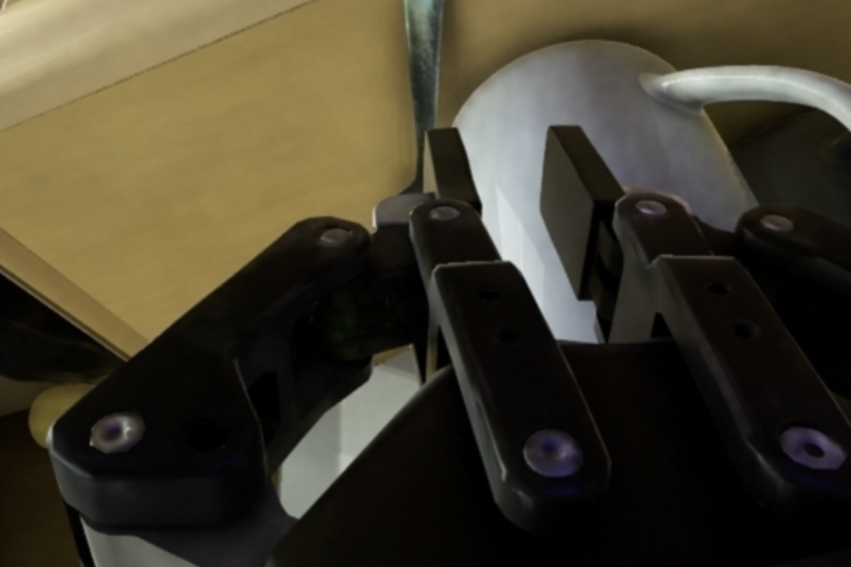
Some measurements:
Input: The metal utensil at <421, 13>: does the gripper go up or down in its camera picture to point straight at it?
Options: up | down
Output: up
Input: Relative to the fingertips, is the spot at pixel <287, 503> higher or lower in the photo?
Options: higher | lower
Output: lower
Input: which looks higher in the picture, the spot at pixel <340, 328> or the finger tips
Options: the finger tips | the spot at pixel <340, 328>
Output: the finger tips
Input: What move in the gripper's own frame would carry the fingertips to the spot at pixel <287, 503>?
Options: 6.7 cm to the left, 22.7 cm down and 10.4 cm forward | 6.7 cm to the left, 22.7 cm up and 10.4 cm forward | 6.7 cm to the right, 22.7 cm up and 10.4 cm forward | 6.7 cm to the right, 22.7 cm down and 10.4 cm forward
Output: 6.7 cm to the left, 22.7 cm down and 10.4 cm forward
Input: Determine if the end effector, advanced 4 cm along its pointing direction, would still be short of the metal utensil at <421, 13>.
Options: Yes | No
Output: Yes
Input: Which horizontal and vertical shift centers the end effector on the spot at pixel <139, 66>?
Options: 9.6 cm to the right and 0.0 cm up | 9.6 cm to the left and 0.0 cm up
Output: 9.6 cm to the left and 0.0 cm up
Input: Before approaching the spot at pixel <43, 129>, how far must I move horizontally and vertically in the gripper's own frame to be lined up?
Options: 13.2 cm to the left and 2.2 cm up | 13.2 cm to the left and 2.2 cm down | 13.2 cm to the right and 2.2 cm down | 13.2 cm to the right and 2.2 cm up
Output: 13.2 cm to the left and 2.2 cm down
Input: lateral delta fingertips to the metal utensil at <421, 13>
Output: 1.2 cm to the left
